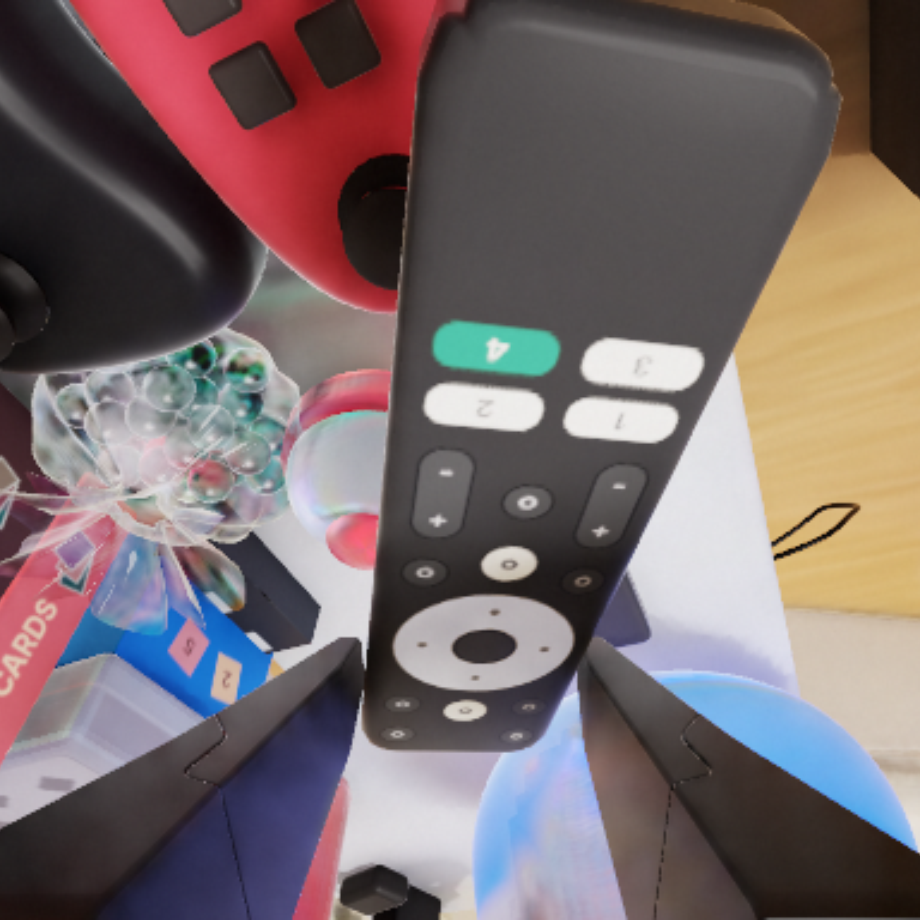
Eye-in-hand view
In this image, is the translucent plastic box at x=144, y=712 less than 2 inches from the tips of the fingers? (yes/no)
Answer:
no
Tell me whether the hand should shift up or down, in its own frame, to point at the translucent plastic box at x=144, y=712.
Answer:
down
